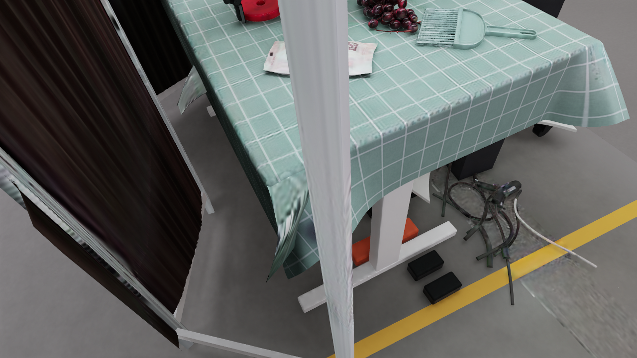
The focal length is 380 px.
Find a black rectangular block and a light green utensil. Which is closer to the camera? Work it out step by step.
Black rectangular block: pixel (431, 289), depth ≈ 107.7 cm
Light green utensil: pixel (469, 21), depth ≈ 67.8 cm
Depths: 67.8 < 107.7
Closer: light green utensil
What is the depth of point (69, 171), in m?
0.633
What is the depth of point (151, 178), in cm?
87.9
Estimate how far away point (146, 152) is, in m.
0.866
